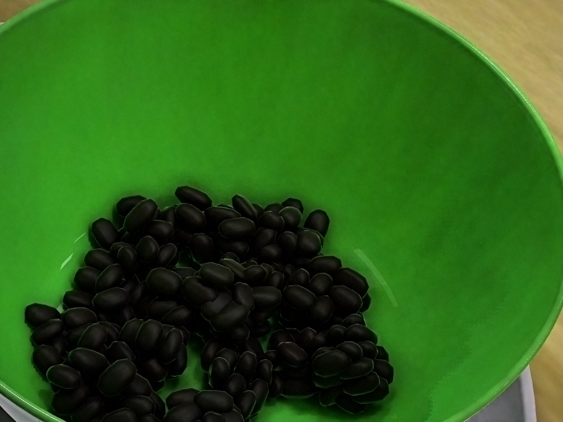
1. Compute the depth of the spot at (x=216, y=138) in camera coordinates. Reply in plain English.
Looks like 47.4 centimeters.
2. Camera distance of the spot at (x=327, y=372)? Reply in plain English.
42.9 centimeters, roughly.
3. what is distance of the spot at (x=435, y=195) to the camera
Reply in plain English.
45.4 centimeters or so.
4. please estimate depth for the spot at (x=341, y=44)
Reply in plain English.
45.8 centimeters from the camera.
